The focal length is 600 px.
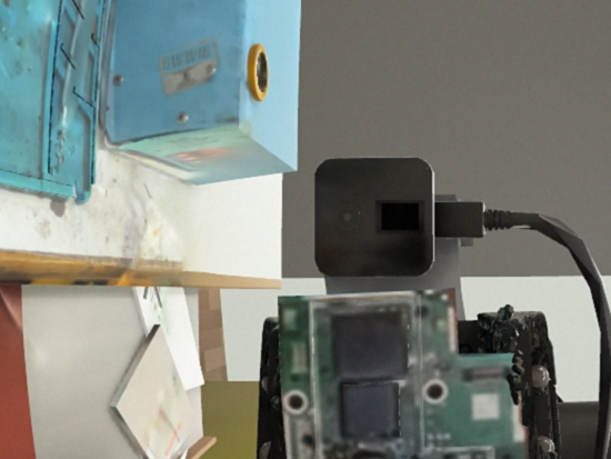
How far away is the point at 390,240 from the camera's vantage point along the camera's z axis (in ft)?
0.669

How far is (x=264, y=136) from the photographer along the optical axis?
37.3 cm

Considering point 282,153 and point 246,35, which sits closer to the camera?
point 246,35

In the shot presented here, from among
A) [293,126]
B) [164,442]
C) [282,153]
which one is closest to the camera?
[282,153]

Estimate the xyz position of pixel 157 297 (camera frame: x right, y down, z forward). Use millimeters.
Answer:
(-128, 56, 505)

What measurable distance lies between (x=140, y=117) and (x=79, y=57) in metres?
0.049

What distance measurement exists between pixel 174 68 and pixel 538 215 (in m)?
0.214

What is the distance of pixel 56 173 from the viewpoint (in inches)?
11.11

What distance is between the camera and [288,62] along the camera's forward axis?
43.6 centimetres

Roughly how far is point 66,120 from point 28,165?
0.040 metres

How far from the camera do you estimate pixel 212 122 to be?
320 millimetres

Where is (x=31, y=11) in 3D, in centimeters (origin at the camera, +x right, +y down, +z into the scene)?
(-13.1, -10.1, 25.1)

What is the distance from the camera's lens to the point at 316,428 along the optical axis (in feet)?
0.359

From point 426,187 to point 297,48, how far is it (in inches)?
11.77

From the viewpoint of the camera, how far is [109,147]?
1.080ft

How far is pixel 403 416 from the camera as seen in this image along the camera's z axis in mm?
107
